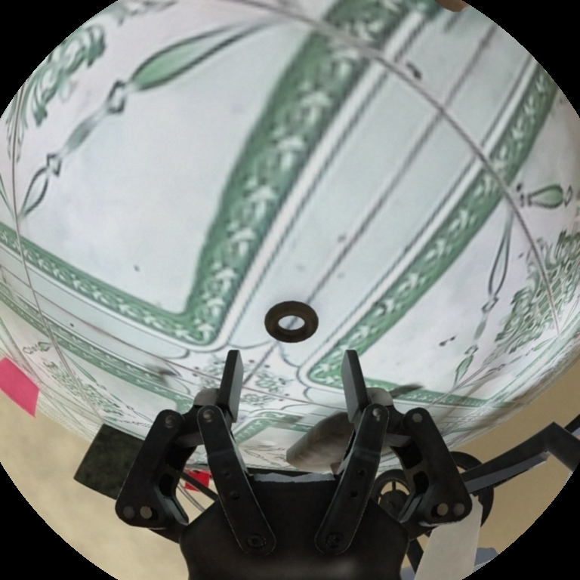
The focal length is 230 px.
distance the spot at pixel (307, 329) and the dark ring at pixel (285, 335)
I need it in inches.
About 0.7 in.
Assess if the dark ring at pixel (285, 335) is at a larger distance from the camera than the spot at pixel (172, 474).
Yes
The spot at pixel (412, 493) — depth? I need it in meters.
About 0.067 m.
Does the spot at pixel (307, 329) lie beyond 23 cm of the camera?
No
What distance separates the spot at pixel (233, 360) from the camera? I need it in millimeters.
About 118 mm from the camera.
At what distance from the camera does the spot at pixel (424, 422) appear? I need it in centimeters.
It's roughly 7.9 cm from the lens.
